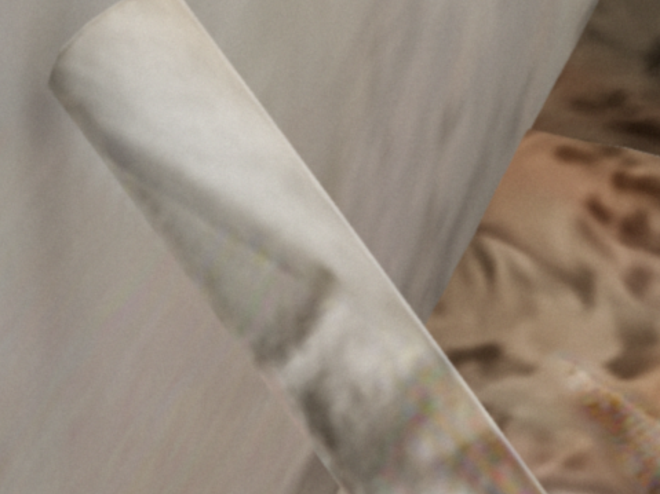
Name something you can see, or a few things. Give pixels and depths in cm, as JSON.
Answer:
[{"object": "pale stick", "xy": [301, 344], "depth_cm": 44.5}]

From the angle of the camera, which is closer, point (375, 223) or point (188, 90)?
point (188, 90)

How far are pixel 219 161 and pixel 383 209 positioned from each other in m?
0.237

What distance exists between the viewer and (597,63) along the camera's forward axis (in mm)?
846

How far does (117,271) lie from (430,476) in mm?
102

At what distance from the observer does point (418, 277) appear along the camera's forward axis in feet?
2.396

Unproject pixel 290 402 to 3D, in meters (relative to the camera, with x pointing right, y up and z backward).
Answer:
(-0.006, -0.022, -0.451)

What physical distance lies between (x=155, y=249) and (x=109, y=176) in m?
0.033

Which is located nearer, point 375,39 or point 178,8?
point 178,8

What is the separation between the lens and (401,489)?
1.447 ft

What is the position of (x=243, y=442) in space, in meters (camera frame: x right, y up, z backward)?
(-0.017, -0.038, -0.618)

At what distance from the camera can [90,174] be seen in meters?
0.501

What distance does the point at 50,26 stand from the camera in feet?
1.541

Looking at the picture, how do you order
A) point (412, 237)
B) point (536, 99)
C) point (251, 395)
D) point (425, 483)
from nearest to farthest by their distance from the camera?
point (425, 483), point (251, 395), point (412, 237), point (536, 99)

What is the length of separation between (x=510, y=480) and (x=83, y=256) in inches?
3.80

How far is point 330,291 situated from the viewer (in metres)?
0.446

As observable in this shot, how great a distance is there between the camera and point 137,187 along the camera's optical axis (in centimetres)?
45.7

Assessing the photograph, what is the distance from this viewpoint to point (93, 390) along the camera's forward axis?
1.725 feet
